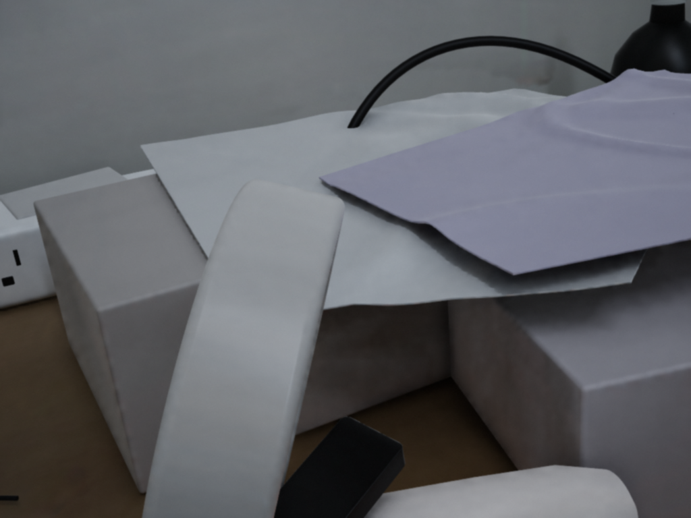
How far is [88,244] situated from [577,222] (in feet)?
0.597

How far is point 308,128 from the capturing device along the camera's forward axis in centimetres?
44.6

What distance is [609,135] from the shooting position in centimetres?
35.4

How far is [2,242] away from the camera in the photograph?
43.9 centimetres

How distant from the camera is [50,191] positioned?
1.609 feet

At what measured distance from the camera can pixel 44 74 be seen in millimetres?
537

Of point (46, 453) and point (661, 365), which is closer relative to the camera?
point (661, 365)

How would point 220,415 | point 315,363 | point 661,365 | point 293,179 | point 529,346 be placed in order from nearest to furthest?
1. point 220,415
2. point 661,365
3. point 529,346
4. point 315,363
5. point 293,179

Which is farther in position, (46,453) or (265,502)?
(46,453)

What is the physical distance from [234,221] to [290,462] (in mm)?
182

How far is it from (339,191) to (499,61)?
0.440 m

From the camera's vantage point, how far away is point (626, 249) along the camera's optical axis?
24.0cm

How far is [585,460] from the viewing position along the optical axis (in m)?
0.238

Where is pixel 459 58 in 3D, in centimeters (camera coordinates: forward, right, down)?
(71.2, 9.7, -17.2)

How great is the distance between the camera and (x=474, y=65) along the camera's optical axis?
722 millimetres

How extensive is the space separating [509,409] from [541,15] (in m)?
0.546

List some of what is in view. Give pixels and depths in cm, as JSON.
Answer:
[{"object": "pale lavender sheet", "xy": [523, 206], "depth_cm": 27.7}]

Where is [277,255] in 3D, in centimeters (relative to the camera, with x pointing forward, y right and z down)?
(14.1, -1.2, -0.1)
